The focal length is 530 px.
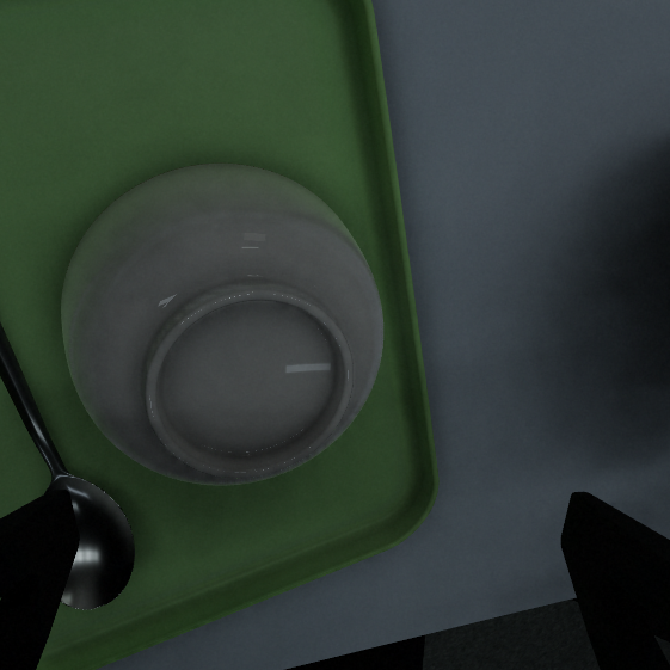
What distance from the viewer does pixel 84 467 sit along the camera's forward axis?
0.706 feet

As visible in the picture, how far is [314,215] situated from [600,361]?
196 millimetres

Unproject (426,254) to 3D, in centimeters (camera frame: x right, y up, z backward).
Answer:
(4.0, 3.5, -22.9)

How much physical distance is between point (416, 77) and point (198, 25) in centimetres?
8.2

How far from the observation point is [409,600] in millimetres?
306

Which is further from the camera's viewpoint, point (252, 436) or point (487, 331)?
point (487, 331)

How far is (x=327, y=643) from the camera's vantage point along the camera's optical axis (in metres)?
0.30

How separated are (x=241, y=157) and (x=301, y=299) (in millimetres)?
75

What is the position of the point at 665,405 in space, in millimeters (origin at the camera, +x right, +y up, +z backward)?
(194, -41, -313)

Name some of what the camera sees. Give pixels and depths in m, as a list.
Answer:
- bowl (234,295): 0.138 m
- metal spoon (106,549): 0.222 m

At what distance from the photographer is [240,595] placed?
0.25m

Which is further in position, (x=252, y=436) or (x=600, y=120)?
(x=600, y=120)

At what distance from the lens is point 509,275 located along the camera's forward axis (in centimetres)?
24.6

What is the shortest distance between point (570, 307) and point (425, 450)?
0.334 feet

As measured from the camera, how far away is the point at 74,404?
204 millimetres

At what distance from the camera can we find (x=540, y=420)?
286 mm

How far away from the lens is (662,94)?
235 mm

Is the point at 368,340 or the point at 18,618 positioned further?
the point at 368,340
